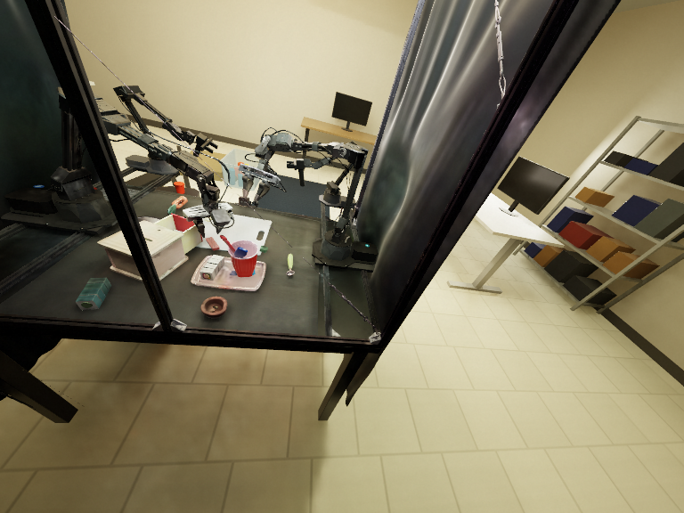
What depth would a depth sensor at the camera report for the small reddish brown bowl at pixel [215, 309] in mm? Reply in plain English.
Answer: 692 mm or so.
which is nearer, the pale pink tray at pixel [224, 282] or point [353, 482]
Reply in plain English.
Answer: The pale pink tray at pixel [224, 282] is closer to the camera.
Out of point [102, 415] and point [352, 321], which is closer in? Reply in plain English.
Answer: It looks like point [352, 321] is nearer.
